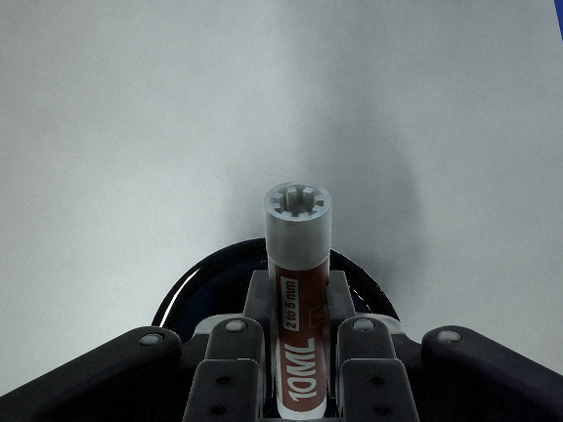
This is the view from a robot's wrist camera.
The spot at x=163, y=89 appears at a camera distance of 0.323 meters.
The distance of the spot at x=24, y=105 from the spot at x=332, y=25 is about 0.181 meters.
The distance between the camera and the spot at x=88, y=250 comes out to 0.320 meters.
From the camera's viewpoint, the farther of the spot at x=359, y=357 and the spot at x=24, y=105 is the spot at x=24, y=105.
The spot at x=332, y=25 has a depth from the camera of 0.321 meters.
By my estimate, the spot at x=316, y=141 is 0.317 meters from the camera.
The spot at x=440, y=4 has a depth from the camera of 0.318 meters.
